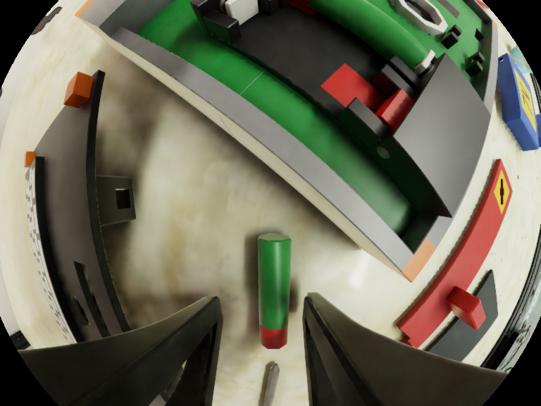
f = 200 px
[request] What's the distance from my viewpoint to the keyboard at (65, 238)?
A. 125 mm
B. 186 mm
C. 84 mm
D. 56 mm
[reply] D
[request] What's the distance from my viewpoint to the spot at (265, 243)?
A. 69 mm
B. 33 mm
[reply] A
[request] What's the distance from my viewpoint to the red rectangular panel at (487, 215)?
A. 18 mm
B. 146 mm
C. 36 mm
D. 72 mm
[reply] D
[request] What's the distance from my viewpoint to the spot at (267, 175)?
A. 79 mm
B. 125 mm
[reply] A
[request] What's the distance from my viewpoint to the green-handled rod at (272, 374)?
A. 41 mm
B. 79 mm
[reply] B
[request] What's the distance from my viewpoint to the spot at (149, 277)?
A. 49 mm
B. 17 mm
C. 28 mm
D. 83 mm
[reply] D
